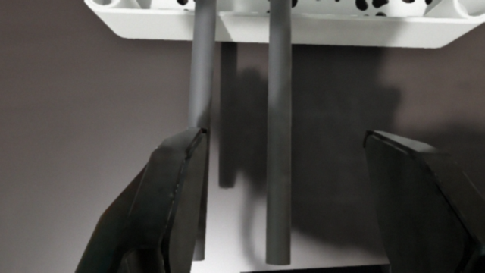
> Are you pointing at the spot at x=102, y=18 closely enough that the miss is under 0.03 m? Answer in JSON.
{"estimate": false}
> How far ahead of the fingertips, along the approach axis, is the spot at x=102, y=18, in metres? Answer in JSON.
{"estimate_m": 0.073}
> Give the along-axis distance from the fingertip plane to the spot at x=283, y=91. In metres, please. Answer in JSON.
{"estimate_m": 0.034}
> Tool tip moves 0.1 m along its heading. Still short of the spot at x=283, y=36 afterwards? Answer in JSON.
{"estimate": false}
